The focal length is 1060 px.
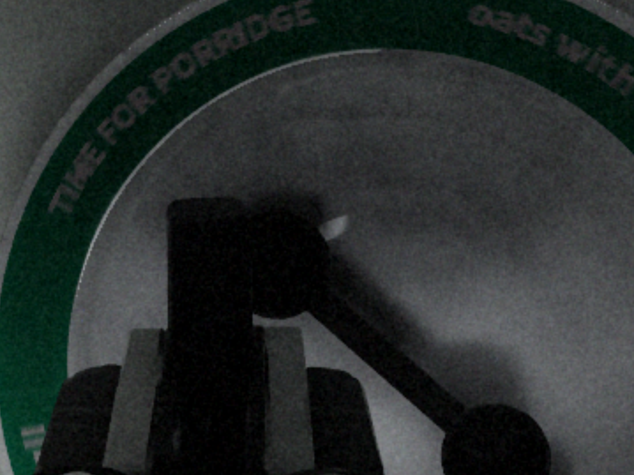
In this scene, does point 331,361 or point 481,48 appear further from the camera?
point 331,361

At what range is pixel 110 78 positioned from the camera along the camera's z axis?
0.214 metres

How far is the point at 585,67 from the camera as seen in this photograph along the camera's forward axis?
20.4 cm

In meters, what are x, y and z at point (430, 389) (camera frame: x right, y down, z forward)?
(0.025, 0.034, 0.237)

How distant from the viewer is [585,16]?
203mm

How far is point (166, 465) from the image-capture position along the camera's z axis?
0.095 meters

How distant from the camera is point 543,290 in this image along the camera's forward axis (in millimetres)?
246

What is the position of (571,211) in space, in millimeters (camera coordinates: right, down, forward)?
(54, -6, 231)

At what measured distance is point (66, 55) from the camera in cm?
26.4

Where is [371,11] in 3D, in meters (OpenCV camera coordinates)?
(0.010, -0.044, 0.207)

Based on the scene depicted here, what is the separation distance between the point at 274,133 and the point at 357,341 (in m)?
0.050

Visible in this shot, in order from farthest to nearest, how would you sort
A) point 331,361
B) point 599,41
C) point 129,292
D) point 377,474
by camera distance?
1. point 331,361
2. point 129,292
3. point 599,41
4. point 377,474

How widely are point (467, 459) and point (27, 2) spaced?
155 mm

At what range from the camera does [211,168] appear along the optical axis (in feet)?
0.756

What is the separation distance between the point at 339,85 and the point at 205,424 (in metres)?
0.111

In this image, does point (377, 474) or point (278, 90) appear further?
point (278, 90)

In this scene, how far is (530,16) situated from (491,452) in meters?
0.100

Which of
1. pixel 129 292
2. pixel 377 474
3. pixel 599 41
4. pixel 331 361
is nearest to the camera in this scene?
pixel 377 474

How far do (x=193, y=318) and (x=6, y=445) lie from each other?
12.1 centimetres

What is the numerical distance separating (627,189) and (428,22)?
0.166 feet

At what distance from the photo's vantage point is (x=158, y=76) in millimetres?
213

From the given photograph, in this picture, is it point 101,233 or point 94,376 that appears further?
point 101,233

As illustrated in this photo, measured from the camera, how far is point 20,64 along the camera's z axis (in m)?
0.265
